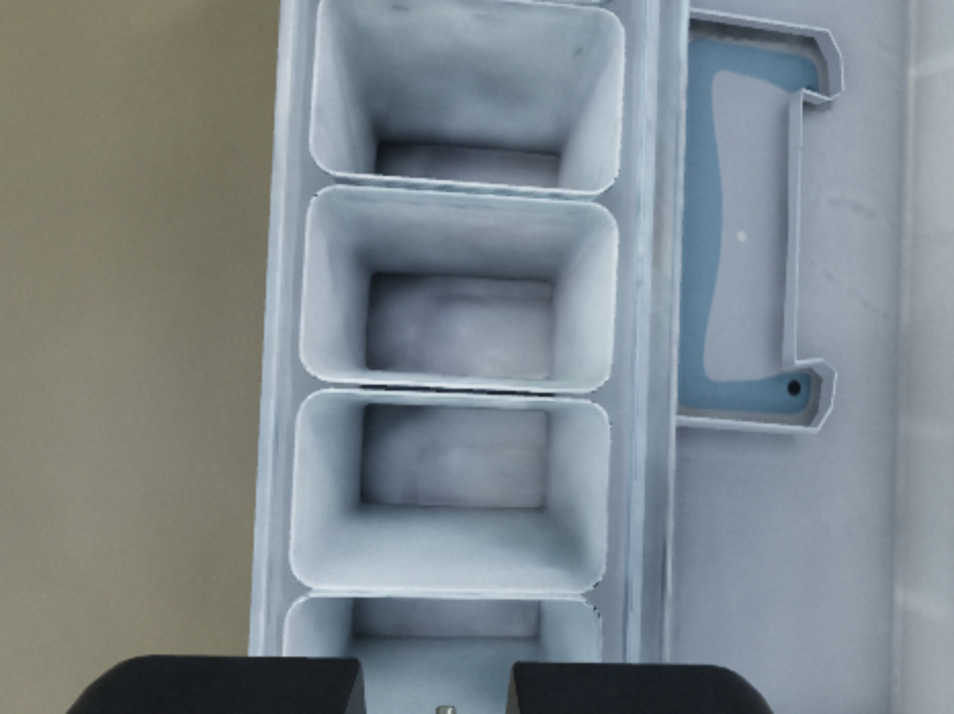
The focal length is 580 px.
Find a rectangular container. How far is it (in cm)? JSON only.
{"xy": [371, 264], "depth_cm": 24.3}
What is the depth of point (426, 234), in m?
0.20
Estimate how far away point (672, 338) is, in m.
0.17
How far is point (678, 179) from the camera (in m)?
0.17
